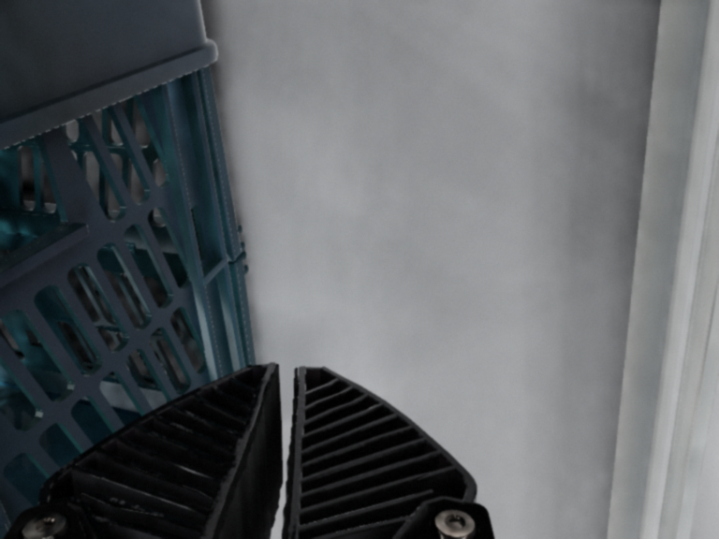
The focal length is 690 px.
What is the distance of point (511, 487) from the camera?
0.207 metres

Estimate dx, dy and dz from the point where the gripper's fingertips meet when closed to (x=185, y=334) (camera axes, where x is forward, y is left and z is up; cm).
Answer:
(8.2, 4.0, 1.1)

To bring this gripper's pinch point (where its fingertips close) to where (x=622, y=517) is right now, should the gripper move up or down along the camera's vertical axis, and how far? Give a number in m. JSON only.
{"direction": "down", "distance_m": 0.039}

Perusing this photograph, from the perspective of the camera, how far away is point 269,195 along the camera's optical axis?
0.620 feet

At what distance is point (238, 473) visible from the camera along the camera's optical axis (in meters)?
0.095

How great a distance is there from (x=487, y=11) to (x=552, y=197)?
1.74 inches

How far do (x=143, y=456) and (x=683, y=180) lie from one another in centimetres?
11.9

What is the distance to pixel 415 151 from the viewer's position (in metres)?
0.168

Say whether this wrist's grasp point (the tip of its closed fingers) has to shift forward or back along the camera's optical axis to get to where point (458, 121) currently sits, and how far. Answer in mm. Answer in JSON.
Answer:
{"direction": "forward", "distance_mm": 32}

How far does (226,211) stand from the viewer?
185 millimetres

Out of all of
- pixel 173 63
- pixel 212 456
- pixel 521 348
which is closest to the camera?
pixel 212 456

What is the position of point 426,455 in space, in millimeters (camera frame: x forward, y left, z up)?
(99, -10, -27)

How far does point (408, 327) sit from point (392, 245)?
2.5 cm

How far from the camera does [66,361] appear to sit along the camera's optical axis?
0.138m

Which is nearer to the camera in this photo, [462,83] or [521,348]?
[462,83]

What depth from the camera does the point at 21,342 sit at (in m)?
0.243

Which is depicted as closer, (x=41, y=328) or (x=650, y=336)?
(x=41, y=328)

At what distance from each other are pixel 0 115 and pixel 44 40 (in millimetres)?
16

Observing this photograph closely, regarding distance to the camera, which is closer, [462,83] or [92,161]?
[462,83]

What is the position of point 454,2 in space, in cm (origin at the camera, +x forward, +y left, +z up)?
(14.9, -2.0, 5.7)

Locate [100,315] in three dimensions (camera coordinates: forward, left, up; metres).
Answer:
(0.221, 0.082, -0.015)

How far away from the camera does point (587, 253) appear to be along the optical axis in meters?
0.165

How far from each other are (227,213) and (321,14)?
0.188 feet

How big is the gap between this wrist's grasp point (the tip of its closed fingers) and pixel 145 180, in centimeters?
6.7

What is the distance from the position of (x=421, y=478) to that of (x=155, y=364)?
0.305ft

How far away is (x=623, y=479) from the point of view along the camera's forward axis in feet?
0.619

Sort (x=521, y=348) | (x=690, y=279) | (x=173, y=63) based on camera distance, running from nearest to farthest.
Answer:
(x=690, y=279) → (x=173, y=63) → (x=521, y=348)
